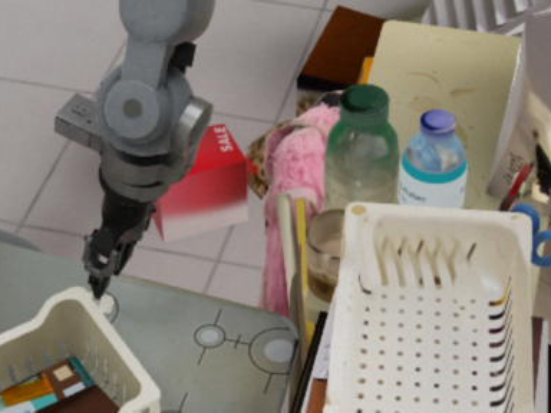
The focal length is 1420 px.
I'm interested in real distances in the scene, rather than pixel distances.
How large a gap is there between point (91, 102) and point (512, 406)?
512 mm

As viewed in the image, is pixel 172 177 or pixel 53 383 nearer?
pixel 172 177

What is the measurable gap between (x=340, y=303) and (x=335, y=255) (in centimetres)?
18.4

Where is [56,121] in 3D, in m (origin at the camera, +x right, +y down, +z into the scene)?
(-0.218, -0.085, 1.412)

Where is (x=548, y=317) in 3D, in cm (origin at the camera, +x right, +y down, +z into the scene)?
(29.0, 11.8, 151.2)

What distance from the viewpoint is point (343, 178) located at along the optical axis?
1558 mm

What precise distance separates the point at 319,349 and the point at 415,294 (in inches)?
4.62

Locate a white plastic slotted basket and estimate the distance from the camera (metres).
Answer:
(75, 321), 1.543 metres

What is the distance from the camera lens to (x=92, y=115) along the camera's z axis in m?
1.41

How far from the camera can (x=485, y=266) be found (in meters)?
1.43

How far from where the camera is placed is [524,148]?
1621 millimetres

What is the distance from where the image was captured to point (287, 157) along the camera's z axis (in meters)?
1.92

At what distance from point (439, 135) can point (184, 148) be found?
0.31 m

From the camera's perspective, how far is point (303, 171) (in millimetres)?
1903

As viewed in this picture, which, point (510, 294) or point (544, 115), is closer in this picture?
point (510, 294)

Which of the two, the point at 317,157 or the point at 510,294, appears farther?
the point at 317,157

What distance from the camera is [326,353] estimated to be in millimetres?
1468

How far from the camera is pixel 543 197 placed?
161.5cm
